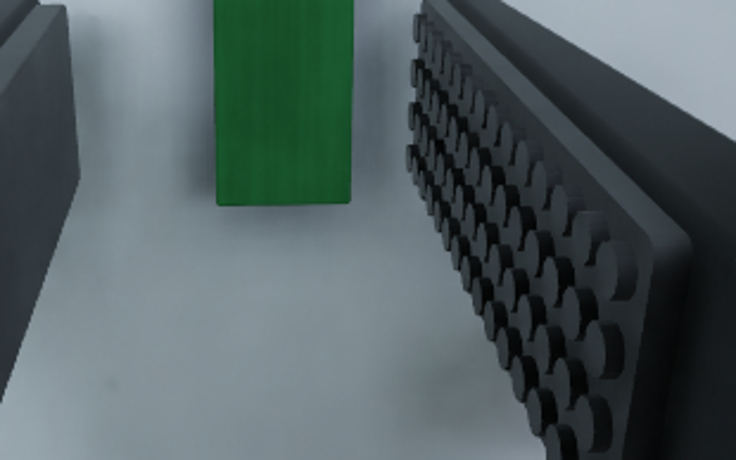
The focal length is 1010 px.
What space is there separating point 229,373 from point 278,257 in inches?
0.80

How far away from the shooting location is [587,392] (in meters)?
0.062

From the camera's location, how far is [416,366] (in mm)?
159

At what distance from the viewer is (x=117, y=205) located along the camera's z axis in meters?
0.146

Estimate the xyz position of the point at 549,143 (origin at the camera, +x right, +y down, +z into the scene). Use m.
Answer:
(0.012, -0.006, 0.068)

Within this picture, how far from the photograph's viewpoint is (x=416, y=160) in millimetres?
108

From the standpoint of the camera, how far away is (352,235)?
15.2 cm

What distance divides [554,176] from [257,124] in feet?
0.256

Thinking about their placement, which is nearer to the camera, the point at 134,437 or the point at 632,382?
the point at 632,382

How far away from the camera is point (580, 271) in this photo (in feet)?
0.205

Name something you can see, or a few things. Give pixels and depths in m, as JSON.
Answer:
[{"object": "green domino", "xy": [274, 46], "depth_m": 0.135}]

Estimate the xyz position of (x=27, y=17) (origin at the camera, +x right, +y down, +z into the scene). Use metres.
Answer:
(-0.033, -0.021, 0.096)

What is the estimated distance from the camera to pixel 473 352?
0.160 meters

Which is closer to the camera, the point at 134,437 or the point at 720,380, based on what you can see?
the point at 720,380

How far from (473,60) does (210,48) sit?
0.064 meters

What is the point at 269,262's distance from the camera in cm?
15.1
